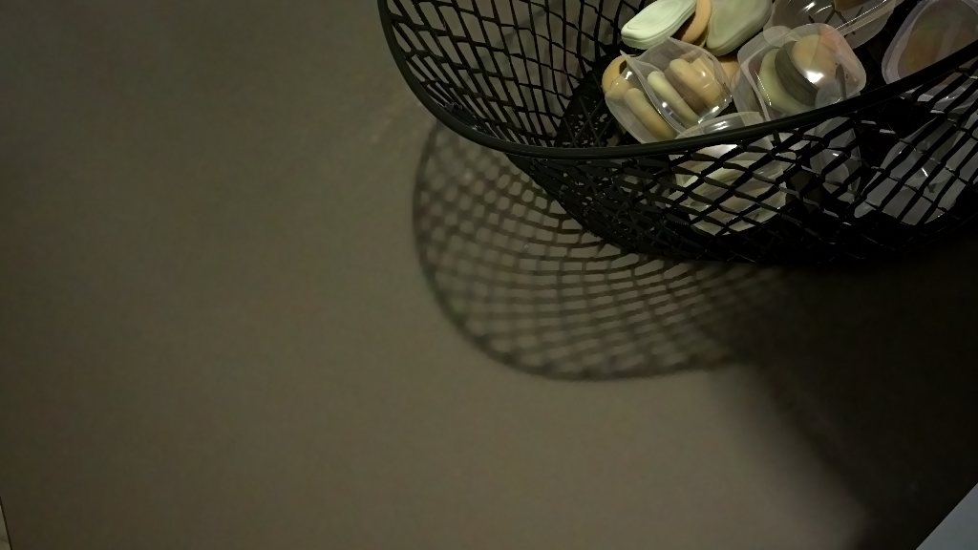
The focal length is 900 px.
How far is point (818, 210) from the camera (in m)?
0.236
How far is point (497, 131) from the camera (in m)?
0.283
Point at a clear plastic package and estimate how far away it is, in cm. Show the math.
Location: (676, 74)
Edges: (612, 113), (716, 58)
Size in the image = √((716 - 612)² + (113 - 58)²) = 118 px
True size ≈ 3.8 cm
Depth = focal length × true size / size in the image = 900 × 3.8 / 118 = 29.0 cm
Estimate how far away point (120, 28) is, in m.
0.516
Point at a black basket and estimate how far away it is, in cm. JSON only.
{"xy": [761, 242], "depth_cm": 28.3}
